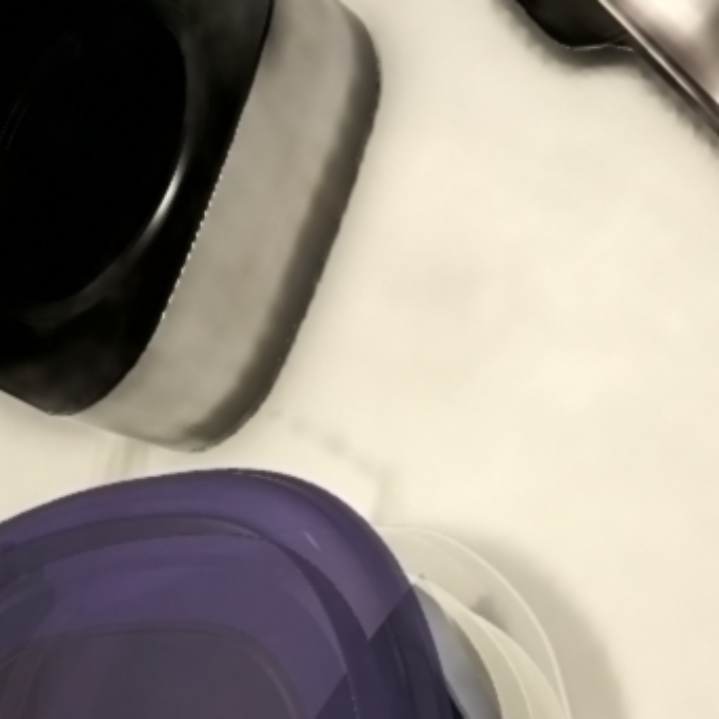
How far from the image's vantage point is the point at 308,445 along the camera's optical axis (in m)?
0.30

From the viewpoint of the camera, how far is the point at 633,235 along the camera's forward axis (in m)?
0.25

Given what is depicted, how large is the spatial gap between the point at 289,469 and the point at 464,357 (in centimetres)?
6.0

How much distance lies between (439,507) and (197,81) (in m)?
0.13

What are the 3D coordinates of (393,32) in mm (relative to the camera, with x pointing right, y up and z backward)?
(10, 93, -323)

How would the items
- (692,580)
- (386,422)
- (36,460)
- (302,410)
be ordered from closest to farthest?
1. (692,580)
2. (386,422)
3. (302,410)
4. (36,460)

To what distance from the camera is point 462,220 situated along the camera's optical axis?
0.941ft

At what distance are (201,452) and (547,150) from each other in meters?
0.13

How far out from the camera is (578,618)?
0.23 meters

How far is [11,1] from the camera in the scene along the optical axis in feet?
1.16

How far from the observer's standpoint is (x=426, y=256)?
0.29m

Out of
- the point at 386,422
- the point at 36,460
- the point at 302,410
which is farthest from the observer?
the point at 36,460

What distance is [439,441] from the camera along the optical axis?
271 millimetres

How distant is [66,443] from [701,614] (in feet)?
0.74

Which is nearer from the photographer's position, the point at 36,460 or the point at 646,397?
the point at 646,397

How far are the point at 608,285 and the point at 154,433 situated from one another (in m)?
0.13

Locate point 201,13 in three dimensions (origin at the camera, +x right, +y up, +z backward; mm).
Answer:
(-42, 93, -306)

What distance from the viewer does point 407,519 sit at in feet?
0.89

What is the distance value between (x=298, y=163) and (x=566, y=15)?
77 mm

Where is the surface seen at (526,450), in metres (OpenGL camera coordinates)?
(0.039, -0.021, -0.255)

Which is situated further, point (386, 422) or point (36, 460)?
point (36, 460)

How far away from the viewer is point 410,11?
1.055ft
